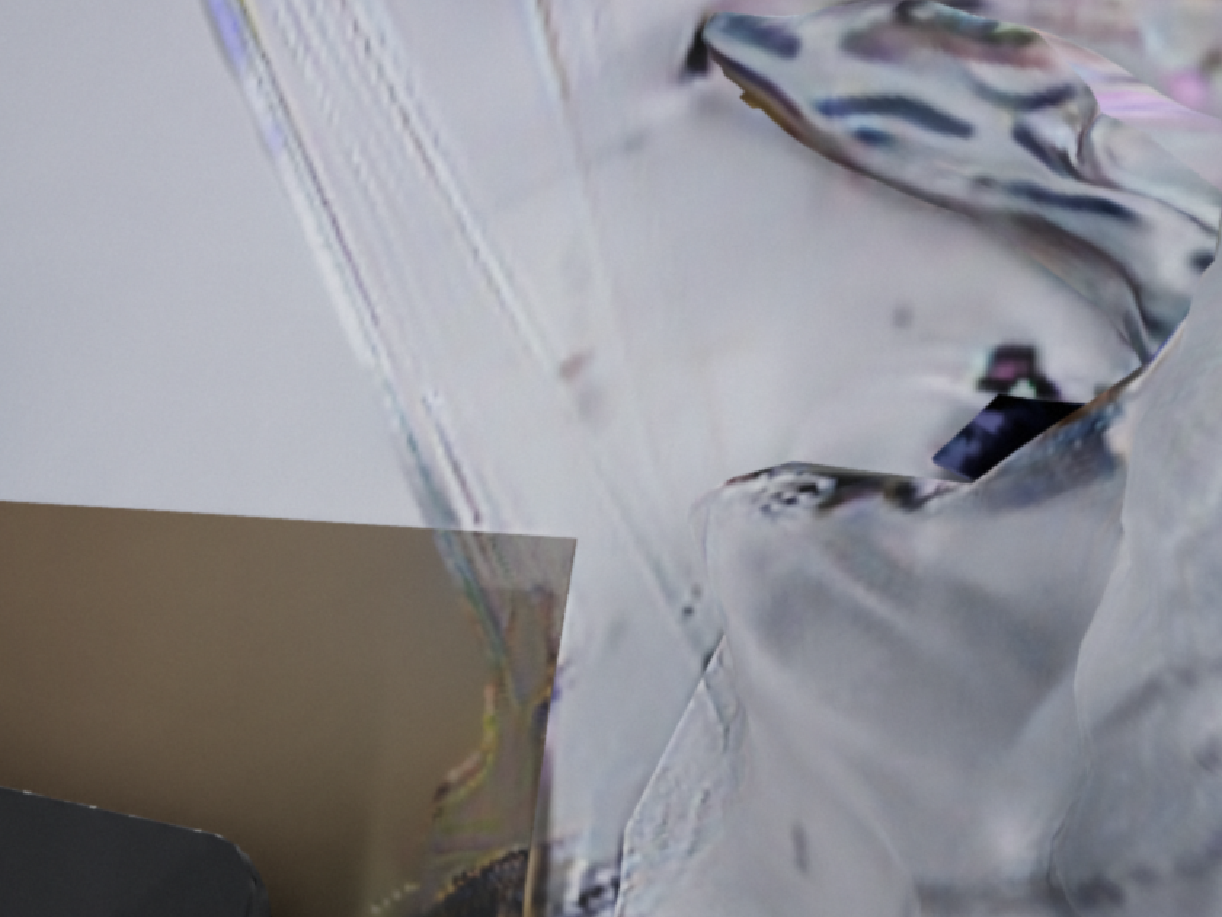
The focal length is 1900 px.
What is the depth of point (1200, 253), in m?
0.41
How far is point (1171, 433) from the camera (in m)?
0.30
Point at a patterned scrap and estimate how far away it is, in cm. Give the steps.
Location: (920, 76)
Opposite edges: (924, 202), (1036, 29)
Apparent size = sqrt((1036 - 924)**2 + (202 - 29)**2) = 206 px
Physical size ~ 4.5 cm
Depth = focal length * physical size / apparent size = 1900 * 4.5 / 206 = 41.5 cm
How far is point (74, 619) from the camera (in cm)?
49.2
